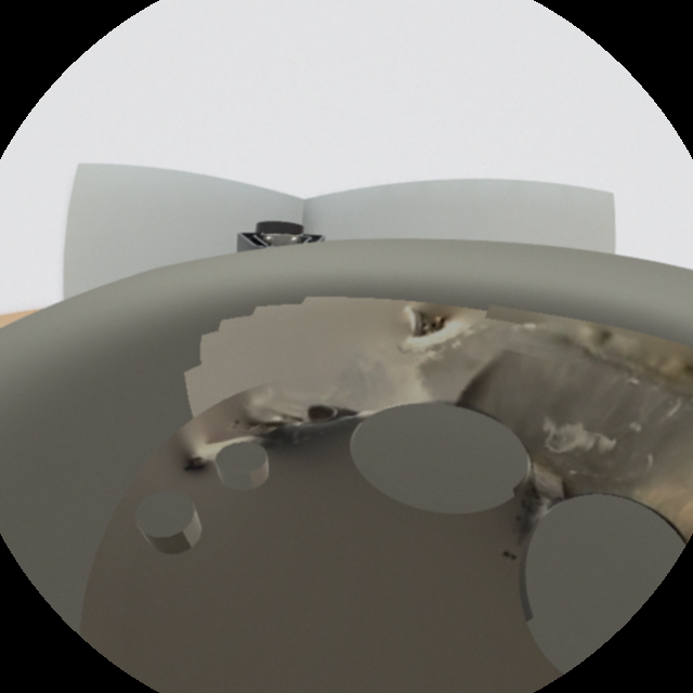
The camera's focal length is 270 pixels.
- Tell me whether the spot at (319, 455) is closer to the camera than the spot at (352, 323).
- yes
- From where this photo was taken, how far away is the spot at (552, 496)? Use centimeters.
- I'd estimate 8 cm.
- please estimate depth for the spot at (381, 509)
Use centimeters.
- Somewhere near 9 cm.
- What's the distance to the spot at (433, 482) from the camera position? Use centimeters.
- It's 10 cm away.
